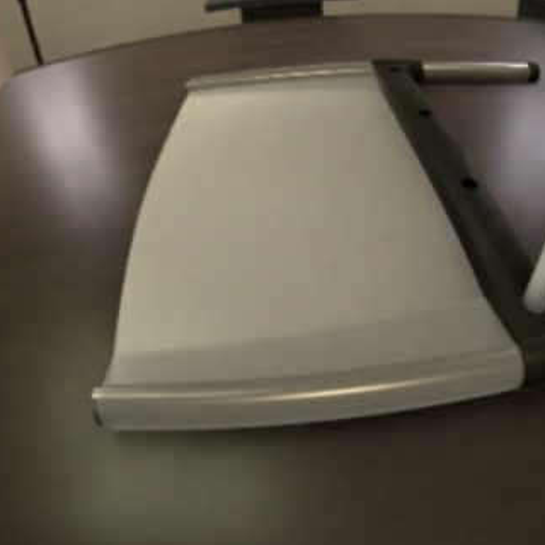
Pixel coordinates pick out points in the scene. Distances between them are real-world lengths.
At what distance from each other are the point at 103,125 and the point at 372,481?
11.86 inches

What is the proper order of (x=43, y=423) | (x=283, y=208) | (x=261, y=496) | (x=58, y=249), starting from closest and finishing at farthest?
(x=261, y=496), (x=43, y=423), (x=283, y=208), (x=58, y=249)

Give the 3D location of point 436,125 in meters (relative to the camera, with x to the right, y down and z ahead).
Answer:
(0.091, -0.081, 0.224)

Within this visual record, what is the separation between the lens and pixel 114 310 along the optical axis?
18.1cm

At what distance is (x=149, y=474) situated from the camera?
131mm

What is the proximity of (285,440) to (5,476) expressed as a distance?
0.104m

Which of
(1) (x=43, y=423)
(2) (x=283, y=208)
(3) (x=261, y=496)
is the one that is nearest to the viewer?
(3) (x=261, y=496)

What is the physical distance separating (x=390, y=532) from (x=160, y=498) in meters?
0.070

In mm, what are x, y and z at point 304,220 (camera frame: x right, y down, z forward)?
(13, -22, 184)

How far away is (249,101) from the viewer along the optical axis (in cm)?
27.7

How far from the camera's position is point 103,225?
222 millimetres

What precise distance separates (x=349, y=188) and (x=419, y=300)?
6.9 cm

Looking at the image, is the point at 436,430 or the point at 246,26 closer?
the point at 436,430

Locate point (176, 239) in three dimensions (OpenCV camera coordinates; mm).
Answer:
(-40, -13, 179)

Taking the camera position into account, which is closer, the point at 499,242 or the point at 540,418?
the point at 540,418

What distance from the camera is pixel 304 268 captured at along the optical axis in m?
0.167

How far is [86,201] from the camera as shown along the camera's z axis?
0.240m

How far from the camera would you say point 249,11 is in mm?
606

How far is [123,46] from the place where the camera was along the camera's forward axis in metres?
0.461

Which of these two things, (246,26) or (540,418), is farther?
(246,26)

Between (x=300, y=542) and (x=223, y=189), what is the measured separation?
0.487 feet

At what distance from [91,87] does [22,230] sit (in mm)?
212

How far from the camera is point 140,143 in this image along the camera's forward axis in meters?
0.279
